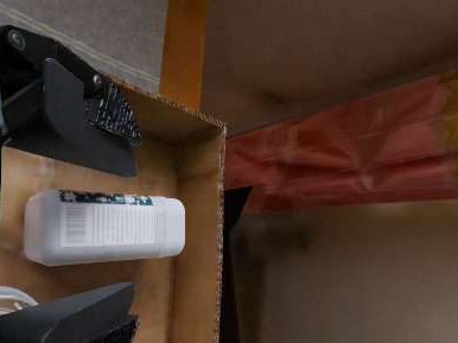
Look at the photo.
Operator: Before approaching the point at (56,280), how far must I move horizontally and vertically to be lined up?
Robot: left: 5.8cm and down: 3.4cm
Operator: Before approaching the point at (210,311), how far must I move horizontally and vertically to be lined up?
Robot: right: 3.8cm and down: 6.2cm
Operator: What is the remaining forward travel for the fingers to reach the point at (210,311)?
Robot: 4.4cm
